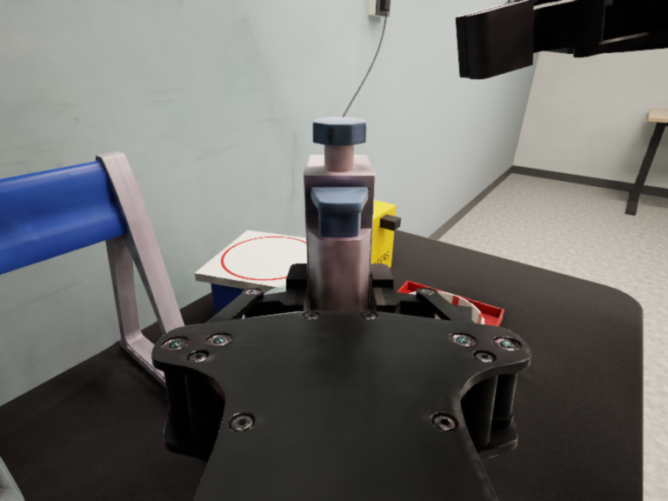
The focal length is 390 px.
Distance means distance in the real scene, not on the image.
distance from the spot at (301, 230) to the spot at (350, 45): 61.3 cm
distance from the spot at (60, 188) to the spot at (277, 358): 33.4 cm
distance from the spot at (268, 303) to the spot at (551, 41): 12.2 cm
the spot at (551, 41) z-depth: 12.1 cm
the spot at (60, 188) range from camera: 33.0 cm
nearer of the spot at (350, 45) and the spot at (277, 358): the spot at (277, 358)
